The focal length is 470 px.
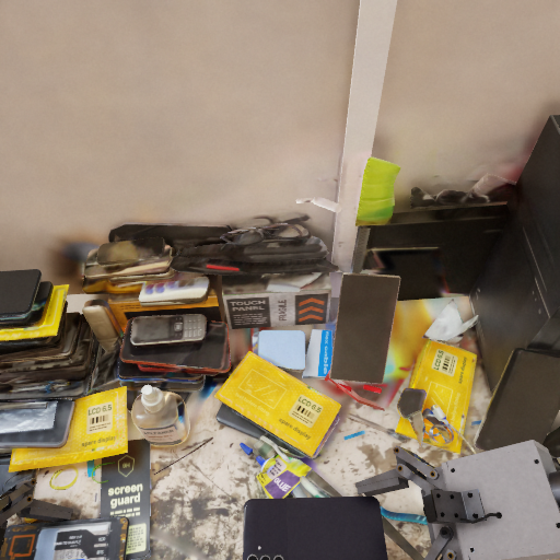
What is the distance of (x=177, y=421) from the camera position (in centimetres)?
61.3

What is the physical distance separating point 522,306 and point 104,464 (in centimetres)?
60.2

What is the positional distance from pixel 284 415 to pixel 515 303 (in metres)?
0.350

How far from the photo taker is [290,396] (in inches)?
26.79

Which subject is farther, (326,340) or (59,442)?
(326,340)

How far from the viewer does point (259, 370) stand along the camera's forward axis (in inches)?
27.84

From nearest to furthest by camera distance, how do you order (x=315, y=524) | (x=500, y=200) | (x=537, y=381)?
(x=315, y=524), (x=537, y=381), (x=500, y=200)

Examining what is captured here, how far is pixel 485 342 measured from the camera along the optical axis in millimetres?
736

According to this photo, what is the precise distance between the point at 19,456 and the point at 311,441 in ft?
1.303

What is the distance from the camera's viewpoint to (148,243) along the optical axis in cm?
71.4

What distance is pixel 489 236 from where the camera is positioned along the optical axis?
69.5cm

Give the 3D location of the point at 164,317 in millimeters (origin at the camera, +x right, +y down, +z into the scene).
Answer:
(-174, 57, 711)

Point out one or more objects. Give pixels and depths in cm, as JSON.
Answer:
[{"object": "key", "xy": [408, 406], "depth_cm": 67.8}, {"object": "black flat packet", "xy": [127, 492], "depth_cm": 62.8}, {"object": "yellow packet", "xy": [278, 393], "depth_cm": 68.4}, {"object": "keypad phone", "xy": [155, 336], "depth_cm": 69.2}]

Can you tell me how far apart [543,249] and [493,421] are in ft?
0.787

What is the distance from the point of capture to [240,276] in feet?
2.388

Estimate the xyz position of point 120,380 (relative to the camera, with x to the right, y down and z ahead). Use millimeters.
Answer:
(-235, 148, 695)

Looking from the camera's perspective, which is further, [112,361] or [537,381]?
[112,361]

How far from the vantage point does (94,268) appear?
27.84 inches
